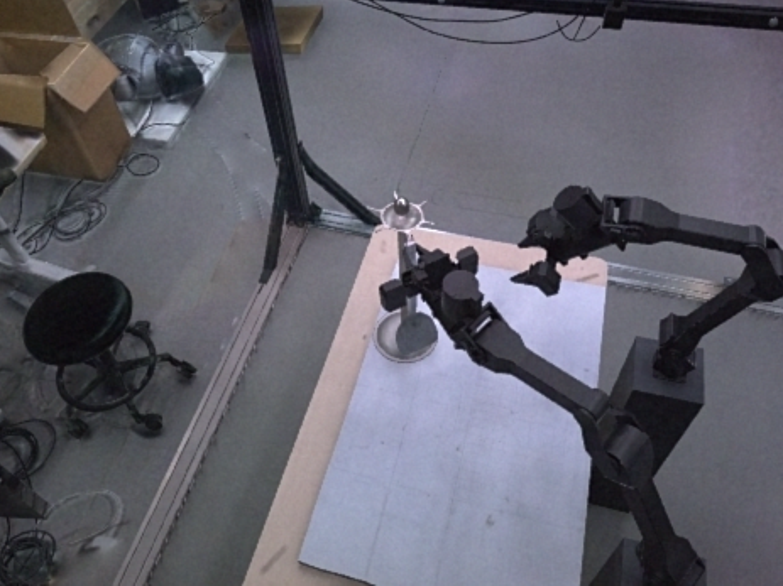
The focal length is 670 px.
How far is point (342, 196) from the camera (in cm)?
254.4
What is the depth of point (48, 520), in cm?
203.4
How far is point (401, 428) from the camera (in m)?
1.417
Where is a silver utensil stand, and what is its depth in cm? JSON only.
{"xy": [399, 222], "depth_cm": 123.7}
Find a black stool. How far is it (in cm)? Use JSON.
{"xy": [58, 340], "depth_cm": 191.0}
